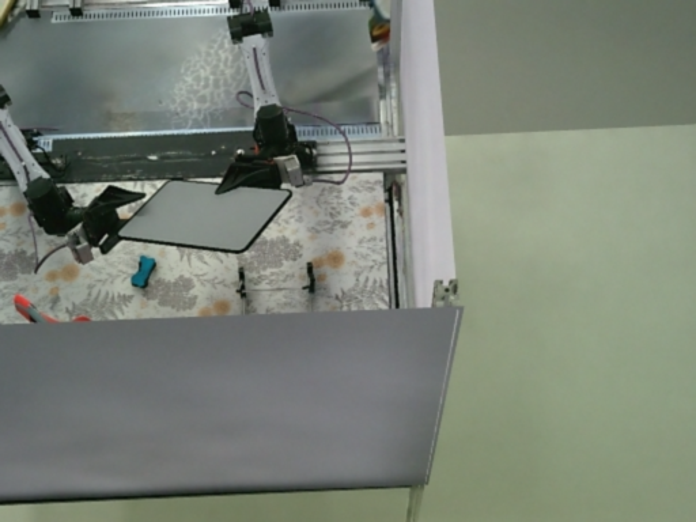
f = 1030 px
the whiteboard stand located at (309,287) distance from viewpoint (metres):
2.31
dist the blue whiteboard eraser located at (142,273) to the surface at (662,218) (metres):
1.72
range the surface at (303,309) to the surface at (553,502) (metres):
1.04
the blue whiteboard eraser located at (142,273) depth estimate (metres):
2.34
